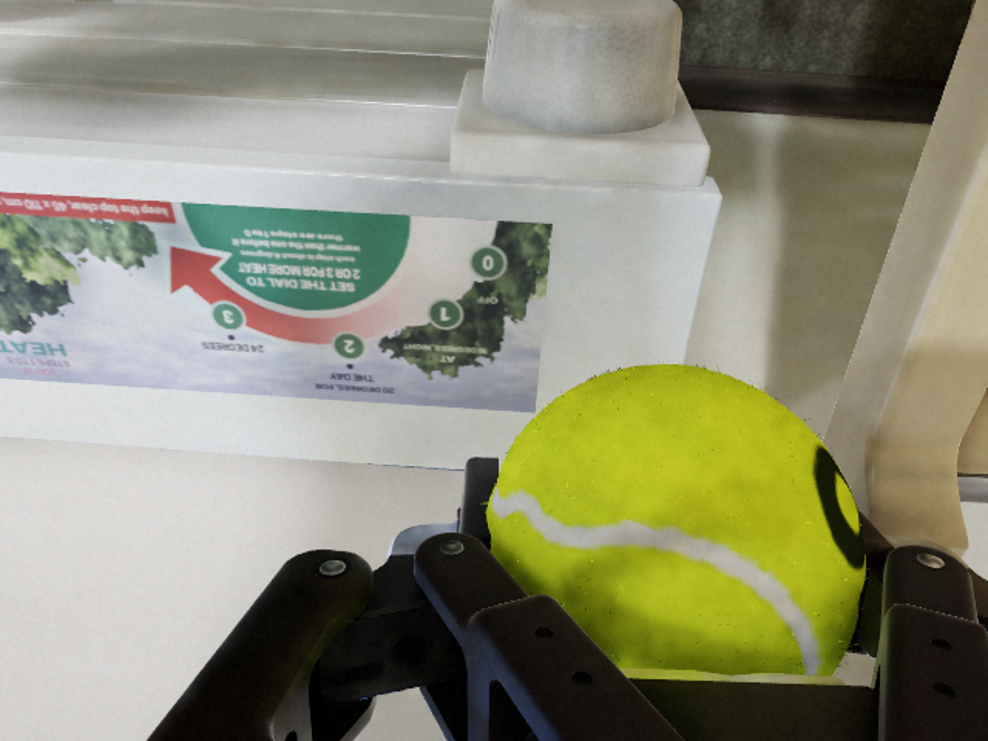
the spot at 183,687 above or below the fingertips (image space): Below.
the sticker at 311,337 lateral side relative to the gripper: Left.
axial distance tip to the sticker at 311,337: 95 mm.
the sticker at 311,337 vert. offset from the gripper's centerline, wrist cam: Up by 11 mm.
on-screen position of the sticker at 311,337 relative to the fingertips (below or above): Above.
